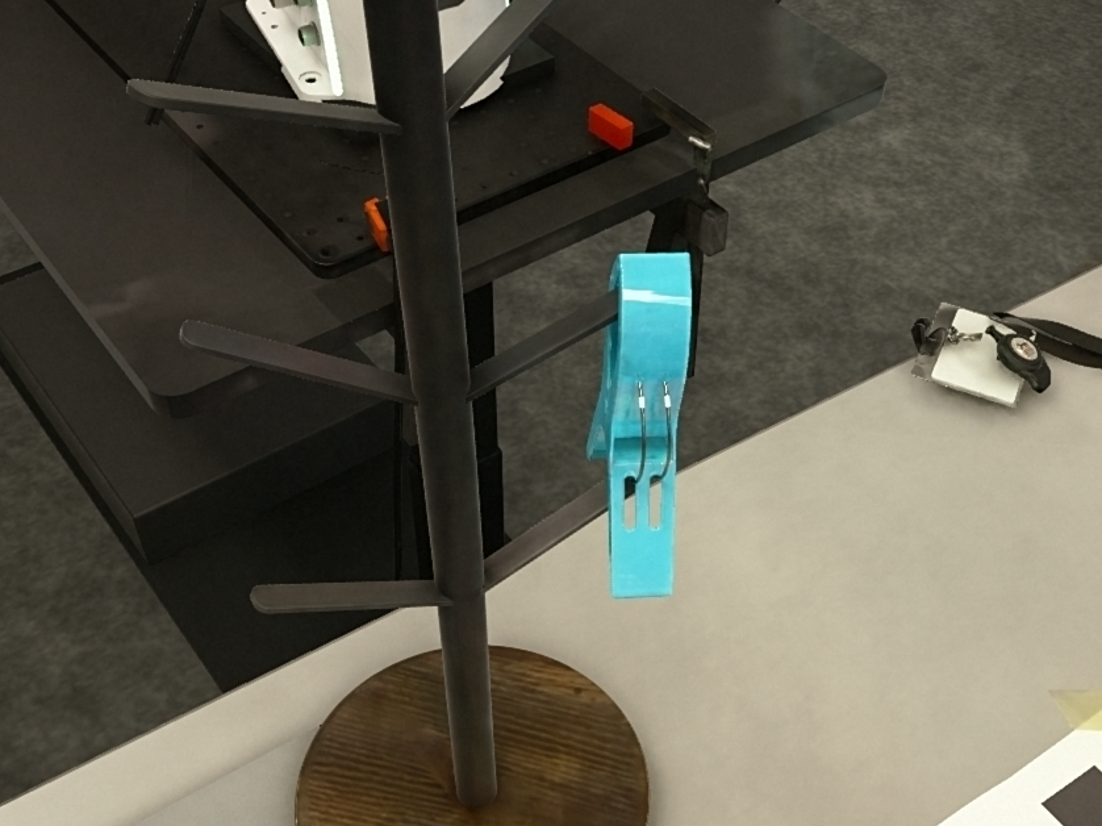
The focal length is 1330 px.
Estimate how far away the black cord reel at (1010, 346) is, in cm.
84.9
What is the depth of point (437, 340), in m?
0.41
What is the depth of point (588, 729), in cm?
65.9
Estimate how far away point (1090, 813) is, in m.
0.66
